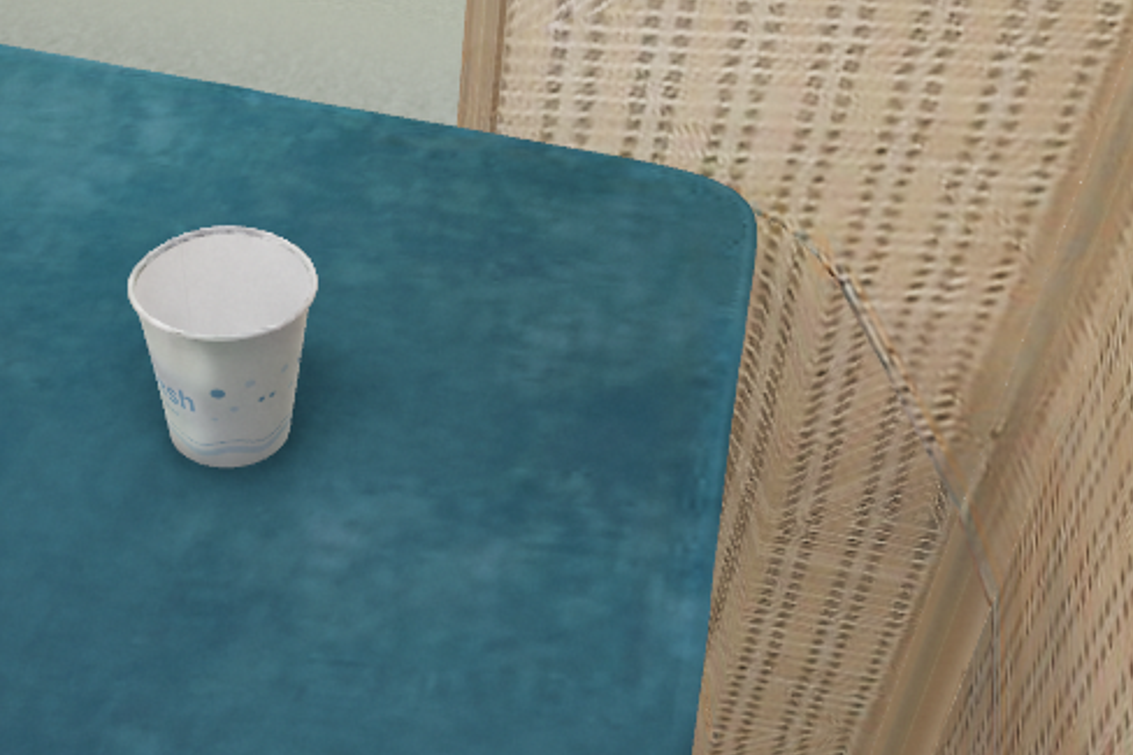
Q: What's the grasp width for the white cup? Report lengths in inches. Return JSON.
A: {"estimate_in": 2.8}
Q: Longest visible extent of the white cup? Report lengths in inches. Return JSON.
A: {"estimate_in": 4.4}
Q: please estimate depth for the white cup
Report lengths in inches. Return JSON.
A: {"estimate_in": 31.0}
